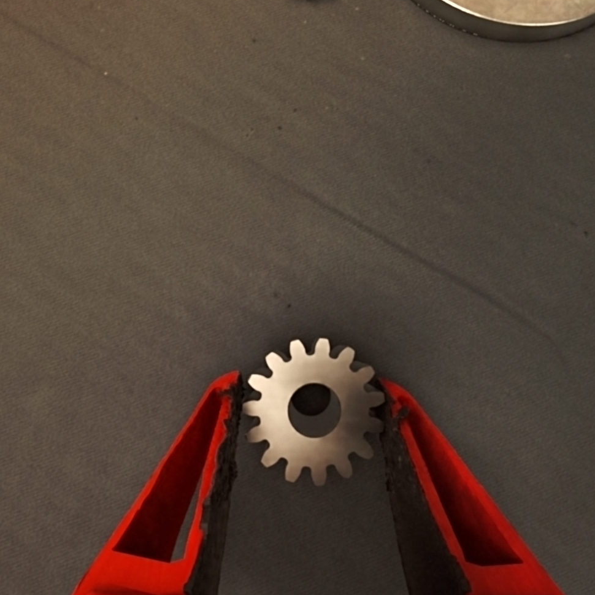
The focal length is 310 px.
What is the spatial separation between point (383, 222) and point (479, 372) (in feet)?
0.240

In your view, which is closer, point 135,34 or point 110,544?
point 110,544

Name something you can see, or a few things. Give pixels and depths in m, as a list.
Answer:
- silver planetary gear (291, 427): 0.087 m

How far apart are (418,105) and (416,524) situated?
0.512 ft

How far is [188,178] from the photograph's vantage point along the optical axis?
13.5cm

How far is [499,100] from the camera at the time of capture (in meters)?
0.141

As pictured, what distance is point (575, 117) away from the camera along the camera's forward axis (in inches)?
5.51

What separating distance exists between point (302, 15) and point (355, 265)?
11.8 cm

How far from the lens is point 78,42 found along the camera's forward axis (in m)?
0.144

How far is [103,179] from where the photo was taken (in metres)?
0.135

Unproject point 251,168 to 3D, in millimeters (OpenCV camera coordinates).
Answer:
(-19, -54, 136)

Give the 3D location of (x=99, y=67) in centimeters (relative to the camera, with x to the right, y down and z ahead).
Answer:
(-8.6, -10.0, 14.3)

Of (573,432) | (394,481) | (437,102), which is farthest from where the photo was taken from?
(437,102)

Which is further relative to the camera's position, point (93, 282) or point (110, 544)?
point (93, 282)

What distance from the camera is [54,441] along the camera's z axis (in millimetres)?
119

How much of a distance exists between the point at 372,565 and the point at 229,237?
0.459 ft

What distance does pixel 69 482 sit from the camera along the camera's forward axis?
0.117 m

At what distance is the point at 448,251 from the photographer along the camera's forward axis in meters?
0.131
